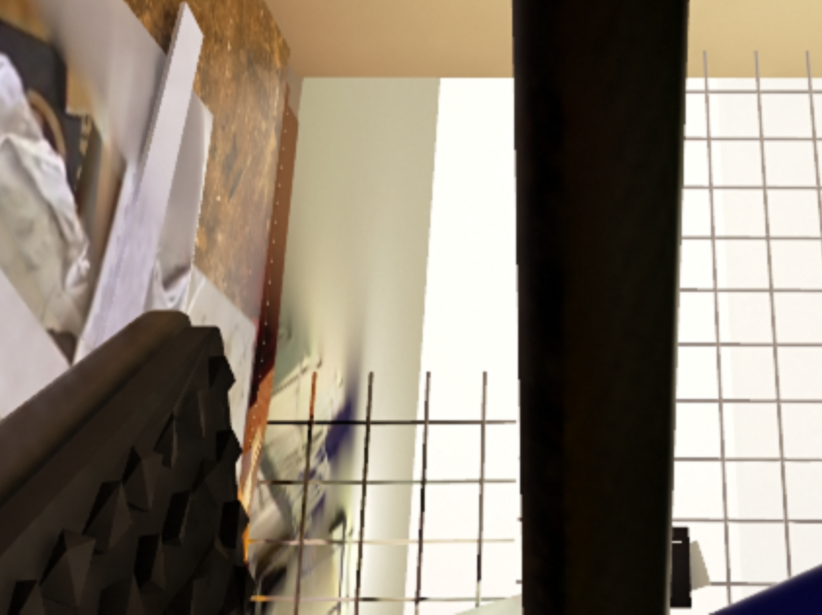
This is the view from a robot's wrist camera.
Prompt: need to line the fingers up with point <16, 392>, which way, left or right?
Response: left

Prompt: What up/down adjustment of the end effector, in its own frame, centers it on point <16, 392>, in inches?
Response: down 6

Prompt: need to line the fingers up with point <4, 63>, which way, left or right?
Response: left

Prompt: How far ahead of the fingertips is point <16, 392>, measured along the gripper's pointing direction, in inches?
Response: 13

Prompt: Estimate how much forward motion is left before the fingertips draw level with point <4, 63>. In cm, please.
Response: 32

